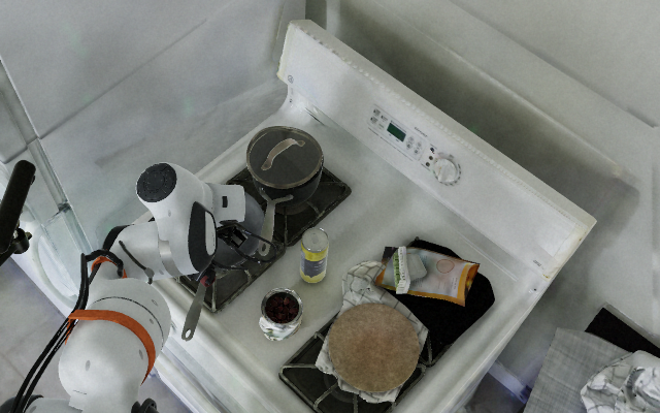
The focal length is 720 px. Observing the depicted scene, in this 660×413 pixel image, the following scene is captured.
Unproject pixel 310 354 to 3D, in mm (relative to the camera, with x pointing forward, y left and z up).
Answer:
(1484, 39, -303)

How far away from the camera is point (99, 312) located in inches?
34.93

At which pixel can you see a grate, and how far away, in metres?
(282,368), 1.422 metres

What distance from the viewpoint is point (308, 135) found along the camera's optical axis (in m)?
1.59

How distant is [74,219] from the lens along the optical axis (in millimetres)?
1544

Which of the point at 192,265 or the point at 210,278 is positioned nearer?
the point at 192,265

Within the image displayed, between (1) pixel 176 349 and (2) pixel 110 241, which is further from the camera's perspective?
(1) pixel 176 349

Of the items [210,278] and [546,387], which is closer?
[210,278]

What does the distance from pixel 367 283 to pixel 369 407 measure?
247 mm

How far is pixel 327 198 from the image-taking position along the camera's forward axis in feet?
5.55

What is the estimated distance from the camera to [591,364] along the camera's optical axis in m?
1.65

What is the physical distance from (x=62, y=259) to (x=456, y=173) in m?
0.87

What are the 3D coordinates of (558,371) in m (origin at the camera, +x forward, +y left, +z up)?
(1.633, -0.515, -0.371)

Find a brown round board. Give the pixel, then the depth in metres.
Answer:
(384,340), 1.443 metres

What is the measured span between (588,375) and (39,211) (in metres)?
1.23

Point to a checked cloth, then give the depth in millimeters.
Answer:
(355, 282), 1498 millimeters

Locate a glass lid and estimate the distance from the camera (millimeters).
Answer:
(279, 152), 1523 millimeters

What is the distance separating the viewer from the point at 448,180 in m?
1.47

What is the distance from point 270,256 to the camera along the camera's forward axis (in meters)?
1.60

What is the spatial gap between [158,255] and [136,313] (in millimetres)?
240

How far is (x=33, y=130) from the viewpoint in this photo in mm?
1285
